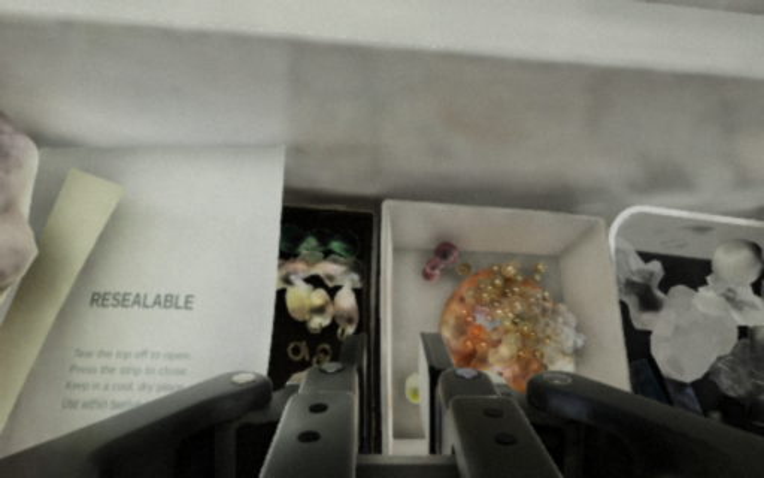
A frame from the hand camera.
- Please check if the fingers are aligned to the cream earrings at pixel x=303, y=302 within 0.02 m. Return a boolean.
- false
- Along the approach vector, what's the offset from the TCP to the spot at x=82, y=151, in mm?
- ~25 mm
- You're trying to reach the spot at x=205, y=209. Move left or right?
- left
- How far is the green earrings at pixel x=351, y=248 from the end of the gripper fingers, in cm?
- ~8.1 cm
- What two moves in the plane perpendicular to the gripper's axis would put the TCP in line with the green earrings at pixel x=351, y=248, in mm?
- 18 mm to the left and 31 mm up
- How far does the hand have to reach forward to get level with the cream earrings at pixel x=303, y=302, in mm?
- ~56 mm
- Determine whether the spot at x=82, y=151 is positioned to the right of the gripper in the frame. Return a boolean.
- false
